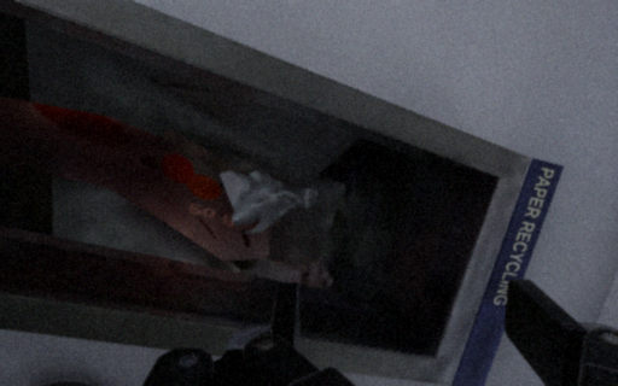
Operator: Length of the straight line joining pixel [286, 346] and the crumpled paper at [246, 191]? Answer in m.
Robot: Just about 0.268 m.
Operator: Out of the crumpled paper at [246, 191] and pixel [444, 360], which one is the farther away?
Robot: the crumpled paper at [246, 191]
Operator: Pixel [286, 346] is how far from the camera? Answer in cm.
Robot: About 11.2 cm.
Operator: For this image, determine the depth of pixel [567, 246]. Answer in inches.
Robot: Its depth is about 12.6 in.
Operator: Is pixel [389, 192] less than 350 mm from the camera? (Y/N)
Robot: N
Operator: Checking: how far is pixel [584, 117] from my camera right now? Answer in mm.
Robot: The camera is 302 mm from pixel [584, 117].
